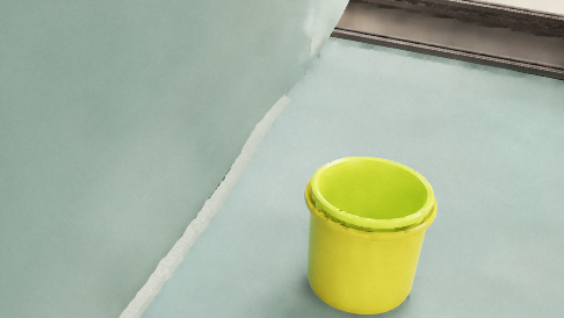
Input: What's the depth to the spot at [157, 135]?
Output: Approximately 618mm.
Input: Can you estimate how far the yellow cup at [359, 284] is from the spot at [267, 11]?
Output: Approximately 367mm.
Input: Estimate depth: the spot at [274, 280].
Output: Approximately 568mm.
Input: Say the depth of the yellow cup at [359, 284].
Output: Approximately 528mm.
